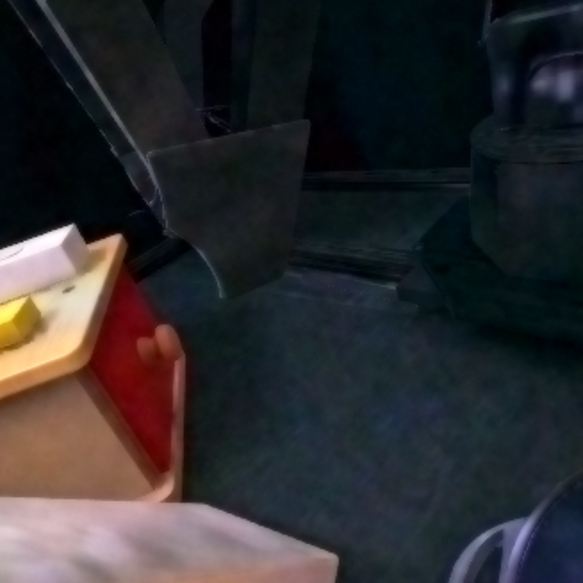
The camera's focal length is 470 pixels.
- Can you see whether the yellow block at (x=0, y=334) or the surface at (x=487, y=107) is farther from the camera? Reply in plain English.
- The more distant is the surface at (x=487, y=107).
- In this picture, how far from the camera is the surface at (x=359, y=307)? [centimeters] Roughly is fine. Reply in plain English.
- Close to 36 cm.
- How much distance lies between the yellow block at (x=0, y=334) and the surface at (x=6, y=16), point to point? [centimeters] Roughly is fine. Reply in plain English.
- Around 37 cm, point to point.
